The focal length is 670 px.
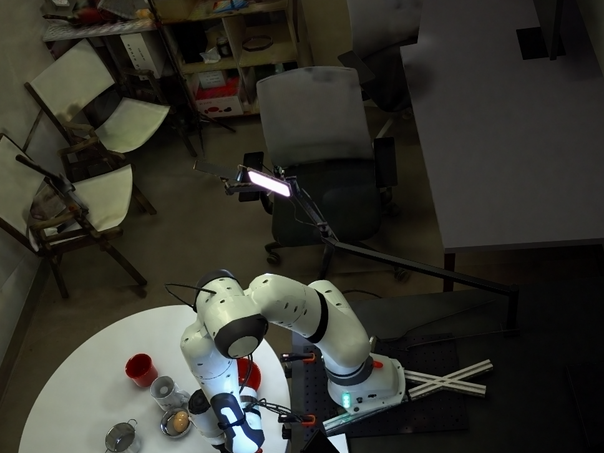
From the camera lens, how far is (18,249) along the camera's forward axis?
3.438m

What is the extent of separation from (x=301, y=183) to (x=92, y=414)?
1411mm

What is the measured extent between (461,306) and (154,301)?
5.963ft

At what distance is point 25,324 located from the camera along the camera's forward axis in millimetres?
3450

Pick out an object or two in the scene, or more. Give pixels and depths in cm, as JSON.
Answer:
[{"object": "armchair", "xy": [5, 178], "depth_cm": 325.1}, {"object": "red mug", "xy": [137, 368], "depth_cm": 229.0}]

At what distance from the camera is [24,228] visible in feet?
10.657

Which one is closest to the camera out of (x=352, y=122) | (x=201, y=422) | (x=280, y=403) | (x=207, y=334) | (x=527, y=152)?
(x=207, y=334)

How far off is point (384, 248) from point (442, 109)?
817 mm

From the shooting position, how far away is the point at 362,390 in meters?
1.847

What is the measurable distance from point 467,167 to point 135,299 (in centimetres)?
182.3

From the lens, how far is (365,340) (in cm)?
162.0

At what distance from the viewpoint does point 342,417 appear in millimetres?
1907

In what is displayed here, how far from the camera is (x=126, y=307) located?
11.276 ft

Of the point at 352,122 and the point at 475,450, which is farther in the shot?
the point at 352,122

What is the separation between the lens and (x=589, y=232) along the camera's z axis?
91.64 inches

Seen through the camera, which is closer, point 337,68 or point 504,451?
point 504,451

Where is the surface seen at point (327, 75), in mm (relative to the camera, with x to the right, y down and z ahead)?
(107, -625, 2797)

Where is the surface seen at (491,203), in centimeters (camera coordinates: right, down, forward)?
(69.9, -8.4, 248.6)
